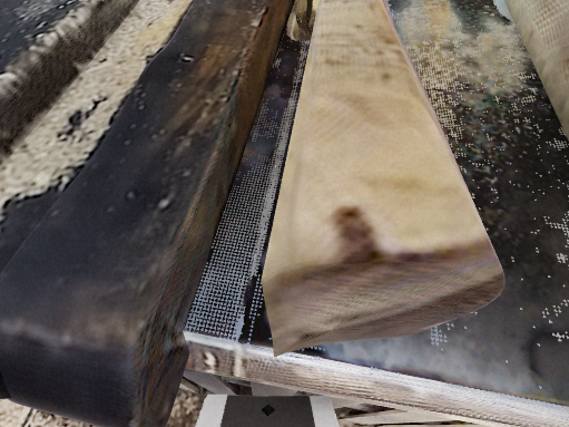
How far must the arm move sideways so the gripper is aligned with point 541,125? (in inches) A rough figure will do.
=> right by 8 inches
Which way and how far, horizontally and vertically, to line the fingers up with the pale wooden plank seen at 378,220? (in inches) A rough figure will do.
=> right by 1 inch, then up by 2 inches
How far does the TCP still need to travel forward to reach the level of point 557,395? (in inches) A rough figure will do.
=> 3 inches
Must the jaws be moved left so they line up with point 308,307?
=> no
Is the gripper currently to the right of point 557,395, so that it must move left?
=> no
In camera terms, does the TCP go up or down to point at point 541,125?
=> up
